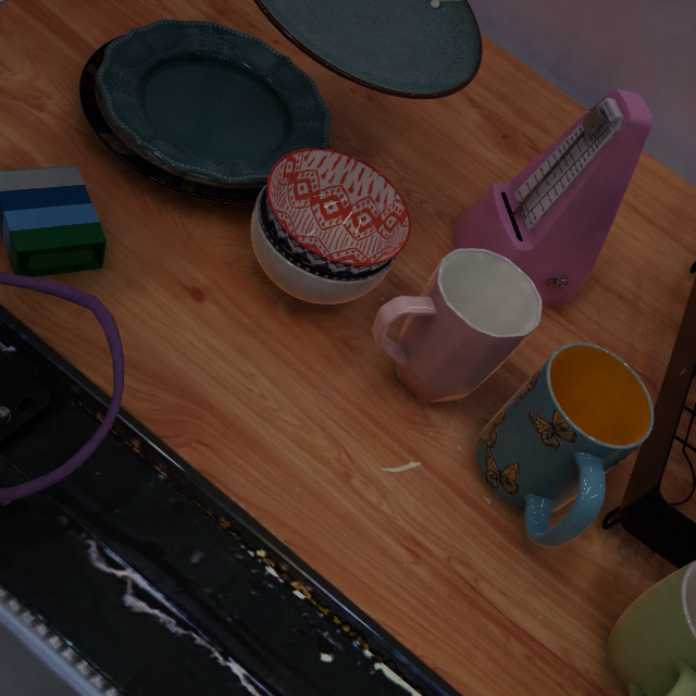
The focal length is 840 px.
* **the black dish rack at pixel x=654, y=532 z-depth:** 61.4 cm
* **the pink metronome at pixel x=569, y=188 or the point at x=122, y=586 in front:** the point at x=122, y=586
* **further back: the dark teal plate at pixel x=197, y=99 or the point at x=221, y=321:** the dark teal plate at pixel x=197, y=99
* **lens-to-blue mug at pixel x=603, y=397 distance:** 62.9 cm
